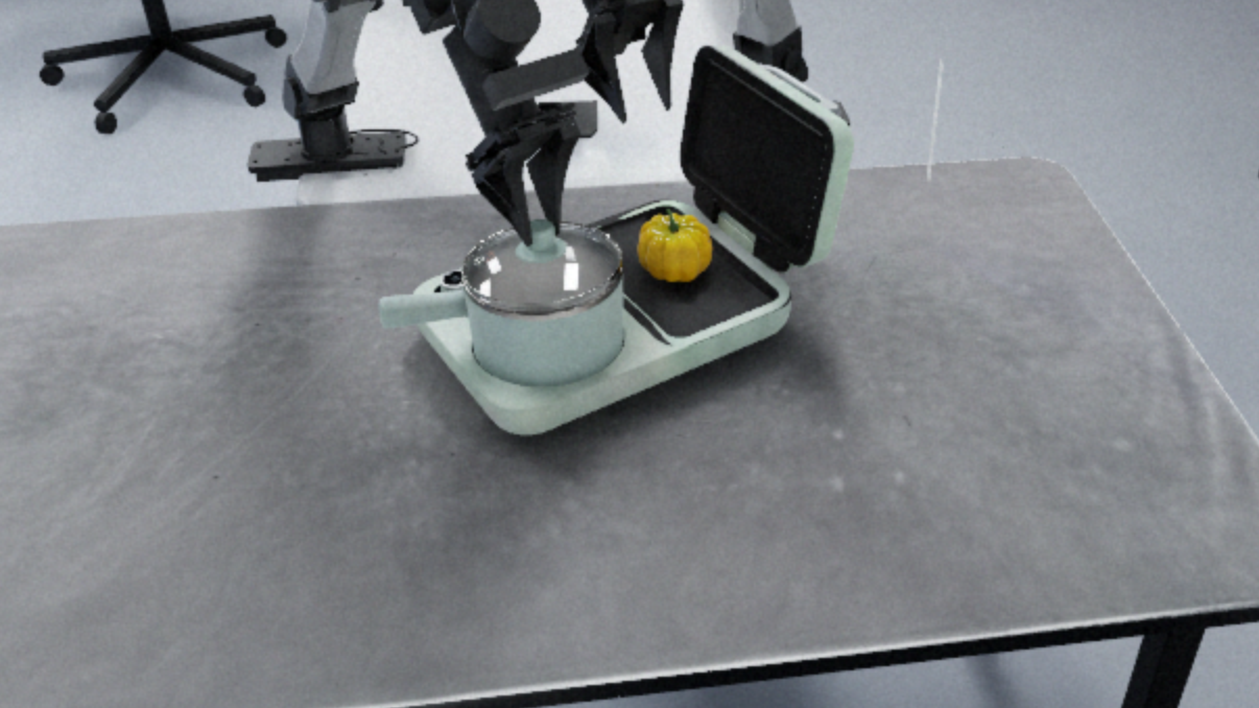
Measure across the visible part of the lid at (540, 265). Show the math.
Real size ≈ 15.6 cm
Edges: (463, 265), (621, 265)
Apparent size = 621 − 463 = 158 px
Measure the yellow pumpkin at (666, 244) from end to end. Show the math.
Real size ≈ 8.1 cm
Edges: (639, 239), (711, 253)
Apparent size = √((711 − 639)² + (253 − 239)²) = 73 px
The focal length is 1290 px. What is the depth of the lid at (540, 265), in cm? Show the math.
Depth = focal length × real size ÷ apparent size = 1290 × 15.6 ÷ 158 = 127.4 cm
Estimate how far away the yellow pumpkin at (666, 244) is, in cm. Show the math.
Depth = focal length × real size ÷ apparent size = 1290 × 8.1 ÷ 73 = 143.1 cm
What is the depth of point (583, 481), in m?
1.24
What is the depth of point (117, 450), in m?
1.27
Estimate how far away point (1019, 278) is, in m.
1.52
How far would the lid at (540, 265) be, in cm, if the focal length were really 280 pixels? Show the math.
Depth = focal length × real size ÷ apparent size = 280 × 15.6 ÷ 158 = 27.6 cm
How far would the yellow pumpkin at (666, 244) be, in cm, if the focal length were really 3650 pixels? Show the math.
Depth = focal length × real size ÷ apparent size = 3650 × 8.1 ÷ 73 = 405.0 cm
